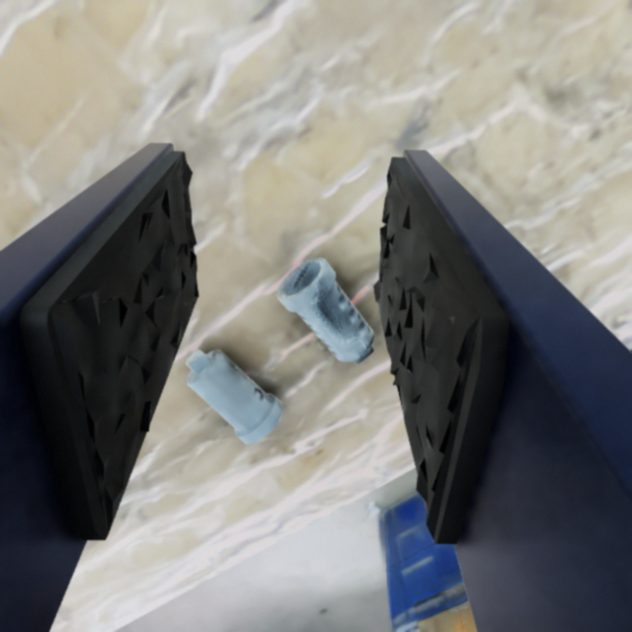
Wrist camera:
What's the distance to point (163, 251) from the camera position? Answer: 6.8 cm
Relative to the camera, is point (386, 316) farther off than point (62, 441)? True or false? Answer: True
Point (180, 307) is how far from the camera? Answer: 7.9 cm
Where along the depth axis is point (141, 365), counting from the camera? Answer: 6.1 cm
